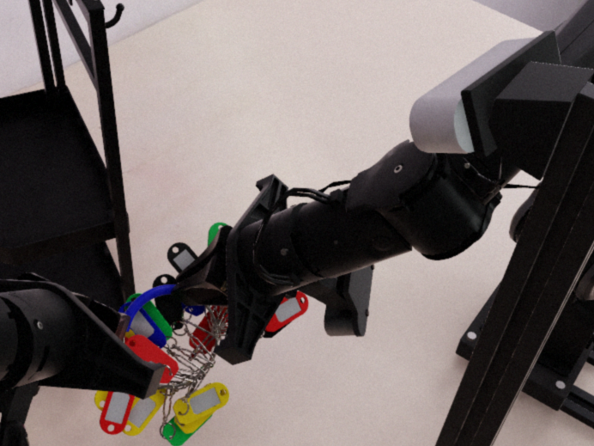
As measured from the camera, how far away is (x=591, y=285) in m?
0.683

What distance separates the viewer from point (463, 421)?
1.555 feet

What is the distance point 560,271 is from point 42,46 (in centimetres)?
56.0

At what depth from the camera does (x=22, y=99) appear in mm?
787

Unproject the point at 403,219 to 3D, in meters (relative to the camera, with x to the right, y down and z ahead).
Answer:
(0.066, -0.002, 0.497)

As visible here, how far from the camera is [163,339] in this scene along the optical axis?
25.42 inches

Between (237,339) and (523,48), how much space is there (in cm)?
29.6

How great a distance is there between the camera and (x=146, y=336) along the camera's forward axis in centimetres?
64.5

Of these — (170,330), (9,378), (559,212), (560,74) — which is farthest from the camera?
(170,330)

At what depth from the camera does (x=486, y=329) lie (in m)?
0.417

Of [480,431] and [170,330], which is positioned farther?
[170,330]

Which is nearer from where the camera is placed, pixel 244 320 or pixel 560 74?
pixel 560 74

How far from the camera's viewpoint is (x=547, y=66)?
336mm

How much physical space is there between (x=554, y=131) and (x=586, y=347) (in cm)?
50.8

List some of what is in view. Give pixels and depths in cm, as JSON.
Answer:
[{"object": "black rack", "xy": [48, 223], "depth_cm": 68.8}]

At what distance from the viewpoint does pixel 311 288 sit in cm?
58.2

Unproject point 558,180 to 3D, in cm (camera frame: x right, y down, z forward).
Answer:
(11.1, -1.8, 33.9)

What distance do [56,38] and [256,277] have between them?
0.342m
